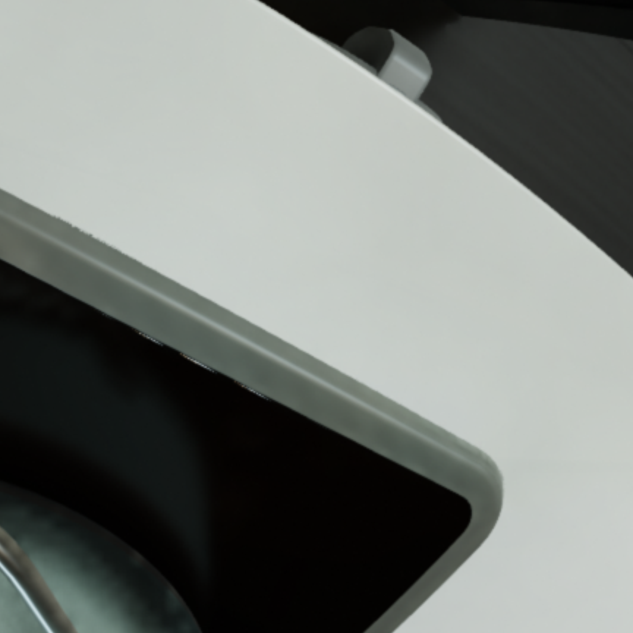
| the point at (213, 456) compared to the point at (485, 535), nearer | The point at (213, 456). |
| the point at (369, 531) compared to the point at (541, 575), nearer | The point at (369, 531). |
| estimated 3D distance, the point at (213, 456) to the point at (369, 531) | 3 centimeters. |
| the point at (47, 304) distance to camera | 10 centimeters. |
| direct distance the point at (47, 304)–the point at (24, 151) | 2 centimeters. |
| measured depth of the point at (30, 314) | 10 centimeters. |
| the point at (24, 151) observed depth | 10 centimeters. |
